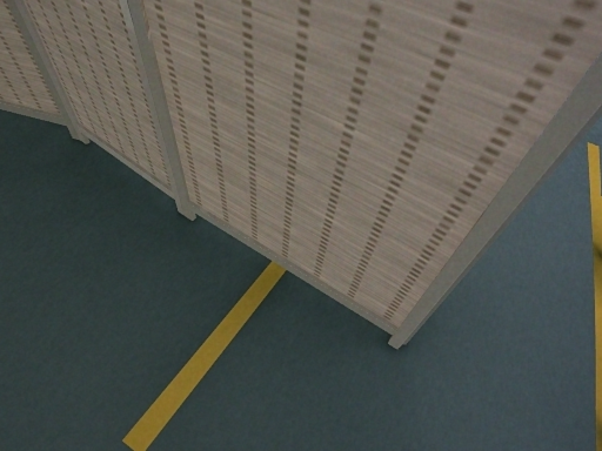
<question>please estimate depth for point (40,78)
(in cm)</question>
<answer>The depth of point (40,78) is 100.7 cm.</answer>
<question>please estimate depth for point (253,120)
(in cm)</question>
<answer>The depth of point (253,120) is 60.3 cm.</answer>
<question>please estimate depth for point (392,249)
(in cm)</question>
<answer>The depth of point (392,249) is 61.6 cm.</answer>
<question>please estimate depth for point (454,219)
(in cm)</question>
<answer>The depth of point (454,219) is 49.6 cm.</answer>
<question>please estimate depth for point (113,67)
(in cm)</question>
<answer>The depth of point (113,67) is 75.9 cm.</answer>
<question>please estimate depth for point (501,72)
(in cm)</question>
<answer>The depth of point (501,72) is 35.0 cm.</answer>
